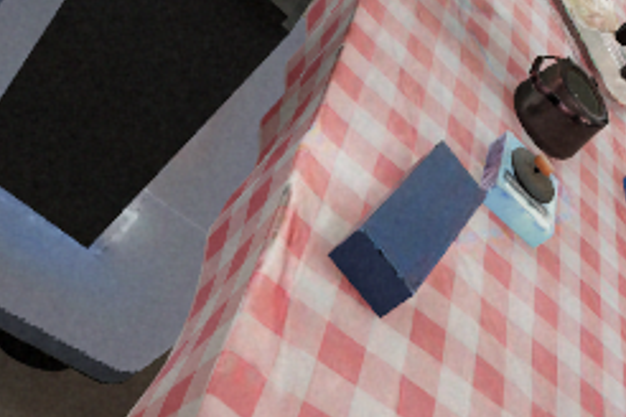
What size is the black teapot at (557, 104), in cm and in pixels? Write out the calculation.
True span ≈ 9.5 cm
Endpoints: (529, 76), (592, 139)
Apparent span = √((592 − 529)² + (139 − 76)²) = 89 px
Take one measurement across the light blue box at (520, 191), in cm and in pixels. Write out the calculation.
True span ≈ 8.8 cm
Endpoints: (486, 157), (554, 226)
Apparent span = √((554 − 486)² + (226 − 157)²) = 97 px
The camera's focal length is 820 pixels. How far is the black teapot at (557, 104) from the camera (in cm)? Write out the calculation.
Depth = focal length × true span / apparent span = 820 × 9.5 / 89 = 87.5 cm
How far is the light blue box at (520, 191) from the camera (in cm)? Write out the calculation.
Depth = focal length × true span / apparent span = 820 × 8.8 / 97 = 74.4 cm
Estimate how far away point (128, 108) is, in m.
0.704
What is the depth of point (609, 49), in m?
1.165
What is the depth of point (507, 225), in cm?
72.6
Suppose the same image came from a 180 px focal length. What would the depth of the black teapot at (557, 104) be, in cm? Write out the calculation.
Depth = focal length × true span / apparent span = 180 × 9.5 / 89 = 19.2 cm
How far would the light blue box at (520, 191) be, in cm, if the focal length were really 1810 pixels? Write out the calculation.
Depth = focal length × true span / apparent span = 1810 × 8.8 / 97 = 164.2 cm
